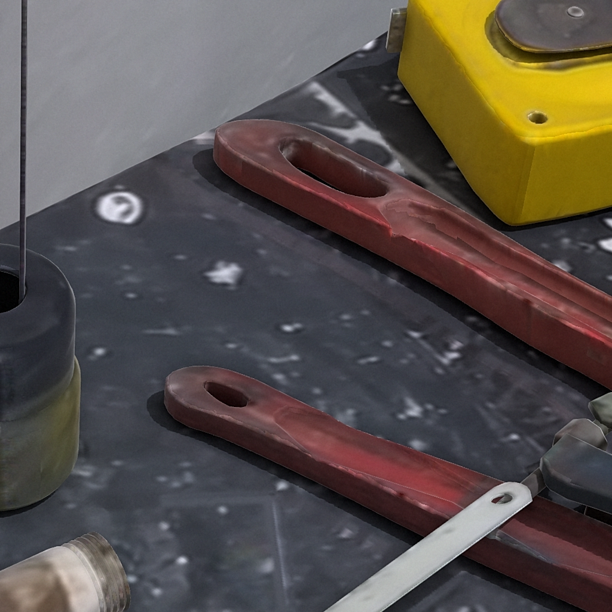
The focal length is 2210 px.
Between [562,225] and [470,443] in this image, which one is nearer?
[470,443]

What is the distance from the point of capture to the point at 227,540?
1.794 ft

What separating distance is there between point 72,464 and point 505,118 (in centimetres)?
16.4

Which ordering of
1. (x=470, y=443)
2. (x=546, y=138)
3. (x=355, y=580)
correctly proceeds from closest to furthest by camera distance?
(x=355, y=580) < (x=470, y=443) < (x=546, y=138)

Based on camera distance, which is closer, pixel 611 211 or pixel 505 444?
pixel 505 444

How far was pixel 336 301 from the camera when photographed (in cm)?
61.4

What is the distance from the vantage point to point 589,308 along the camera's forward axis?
0.605m

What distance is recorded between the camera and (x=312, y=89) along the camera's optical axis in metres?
0.684

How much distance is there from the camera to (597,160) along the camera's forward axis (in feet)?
2.082

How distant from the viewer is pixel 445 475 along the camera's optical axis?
0.555 meters

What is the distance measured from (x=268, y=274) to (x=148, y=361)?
0.049 m

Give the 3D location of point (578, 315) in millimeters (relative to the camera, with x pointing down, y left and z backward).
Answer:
(3, -74, -604)

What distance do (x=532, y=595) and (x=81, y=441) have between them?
121 mm

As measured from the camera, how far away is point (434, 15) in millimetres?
658

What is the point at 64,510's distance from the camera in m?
0.549

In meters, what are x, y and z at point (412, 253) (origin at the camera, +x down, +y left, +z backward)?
(-0.015, -0.030, -0.618)

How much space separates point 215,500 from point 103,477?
29 mm
